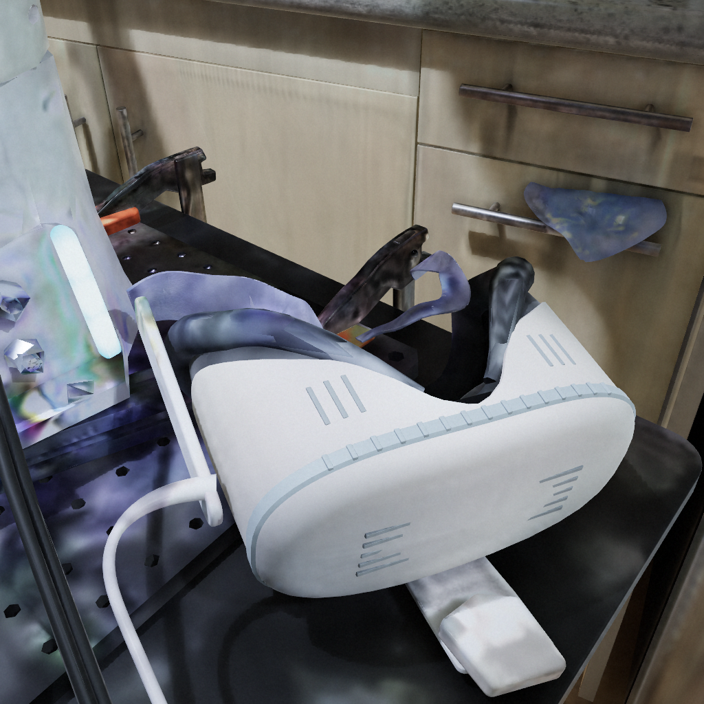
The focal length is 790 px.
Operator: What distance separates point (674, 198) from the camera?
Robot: 72.7 centimeters.
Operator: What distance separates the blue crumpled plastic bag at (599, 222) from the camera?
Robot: 74.2 centimeters.
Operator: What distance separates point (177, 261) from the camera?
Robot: 52.5 centimeters.
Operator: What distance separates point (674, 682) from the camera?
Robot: 83.1 centimeters.
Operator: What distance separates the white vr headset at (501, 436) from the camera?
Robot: 27.2 centimeters.
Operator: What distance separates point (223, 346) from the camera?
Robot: 30.2 centimeters.
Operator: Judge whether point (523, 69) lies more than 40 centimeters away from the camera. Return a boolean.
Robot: True
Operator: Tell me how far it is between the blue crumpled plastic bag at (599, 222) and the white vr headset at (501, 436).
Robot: 52.6 centimeters.
